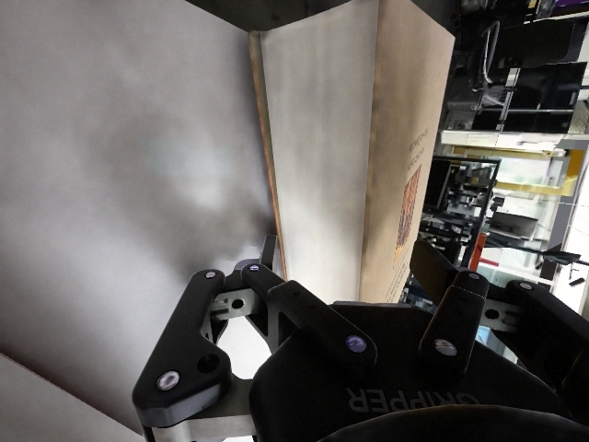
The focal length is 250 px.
> Give me the depth of pixel <265, 207>. Use inches. Use a full sentence.
Pixel <265, 207> sits 5.9 inches from the camera.
> Give me the depth of pixel <69, 22>. Use inches. Use a full sentence.
Pixel <69, 22> sits 2.7 inches from the camera.
> Give me the depth of pixel <462, 375>. Use inches. Use a full sentence.
Pixel <462, 375> sits 2.6 inches from the camera.
> Give me the depth of pixel <586, 363>. Use inches. Use a full sentence.
Pixel <586, 363> sits 2.8 inches from the camera.
> Give me the depth of pixel <152, 198>. Use inches. Use a full sentence.
Pixel <152, 198> sits 3.8 inches from the camera.
> Give me the depth of pixel <341, 293>. Use inches. Use a full sentence.
Pixel <341, 293> sits 5.6 inches from the camera.
